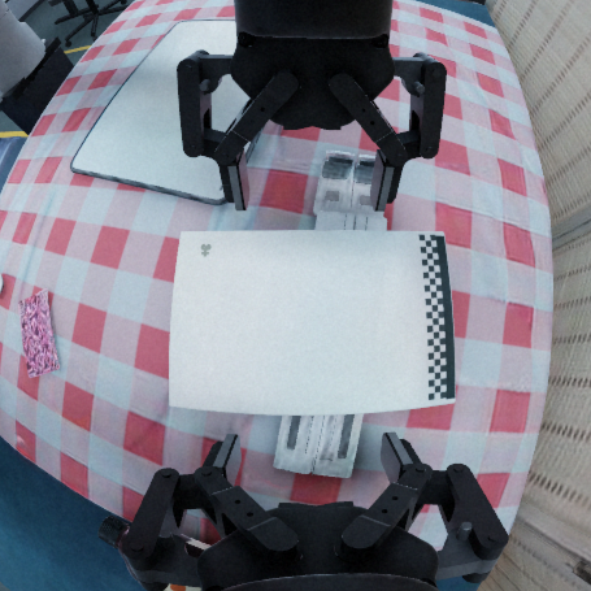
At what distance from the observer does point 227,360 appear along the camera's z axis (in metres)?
0.19

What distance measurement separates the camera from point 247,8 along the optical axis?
0.08 m

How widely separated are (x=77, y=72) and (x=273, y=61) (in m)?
0.48

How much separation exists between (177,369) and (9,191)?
1.289ft

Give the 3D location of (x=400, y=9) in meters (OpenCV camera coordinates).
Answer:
(0.172, -0.457, 0.322)

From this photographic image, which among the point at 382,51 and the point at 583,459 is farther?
the point at 583,459

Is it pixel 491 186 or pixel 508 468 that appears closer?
pixel 508 468

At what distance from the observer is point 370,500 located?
221 mm

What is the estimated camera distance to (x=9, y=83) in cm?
30.2

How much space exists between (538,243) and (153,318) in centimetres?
38.8

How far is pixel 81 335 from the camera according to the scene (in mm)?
251

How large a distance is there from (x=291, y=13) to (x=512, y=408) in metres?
0.33

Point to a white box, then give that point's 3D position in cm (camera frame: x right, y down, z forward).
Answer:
(235, 338), at (-3.7, 2.7, 18.8)

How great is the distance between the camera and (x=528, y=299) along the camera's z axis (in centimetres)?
24.3

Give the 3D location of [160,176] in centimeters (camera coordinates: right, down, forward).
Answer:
(-13.6, -11.6, 27.1)

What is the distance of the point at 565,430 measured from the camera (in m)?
0.25

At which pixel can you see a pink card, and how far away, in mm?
[30,312], 255 mm

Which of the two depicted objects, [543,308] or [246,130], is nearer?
[246,130]

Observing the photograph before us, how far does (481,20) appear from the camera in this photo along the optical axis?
0.32m
